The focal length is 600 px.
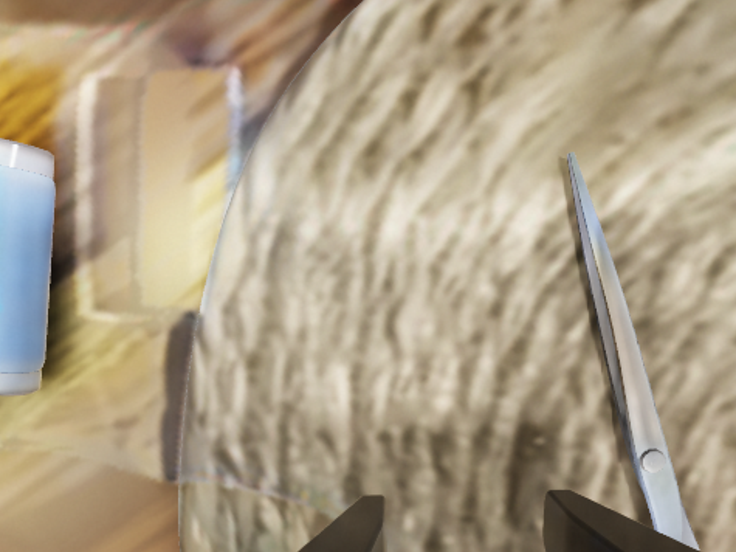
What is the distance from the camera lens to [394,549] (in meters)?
0.133

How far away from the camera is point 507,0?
13.6 cm

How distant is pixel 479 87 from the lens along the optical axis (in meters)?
0.136

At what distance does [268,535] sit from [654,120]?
127 mm

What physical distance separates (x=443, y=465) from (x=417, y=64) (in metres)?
0.088

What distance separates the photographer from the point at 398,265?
0.449 ft

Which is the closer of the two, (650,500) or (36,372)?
(650,500)

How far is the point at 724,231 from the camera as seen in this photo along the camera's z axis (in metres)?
0.127

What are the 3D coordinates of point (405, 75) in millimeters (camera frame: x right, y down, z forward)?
(9, -40, 139)

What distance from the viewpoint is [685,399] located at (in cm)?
12.6

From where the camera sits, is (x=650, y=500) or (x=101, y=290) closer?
(x=650, y=500)

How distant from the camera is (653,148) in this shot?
5.12 inches

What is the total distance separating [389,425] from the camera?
135 mm

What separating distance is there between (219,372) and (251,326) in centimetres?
1.4

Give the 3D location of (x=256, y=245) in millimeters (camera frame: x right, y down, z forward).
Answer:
(-24, -5, 142)
